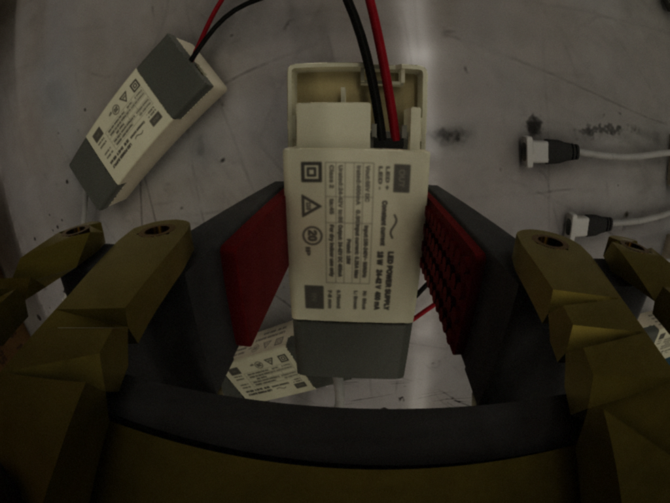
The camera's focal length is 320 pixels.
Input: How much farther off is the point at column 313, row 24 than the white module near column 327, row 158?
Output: Just about 5.7 cm.
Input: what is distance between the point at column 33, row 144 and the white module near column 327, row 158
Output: ~26.8 cm
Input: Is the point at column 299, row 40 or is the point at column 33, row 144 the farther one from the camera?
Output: It would be the point at column 33, row 144.
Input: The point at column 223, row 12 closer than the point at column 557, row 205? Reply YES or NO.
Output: YES
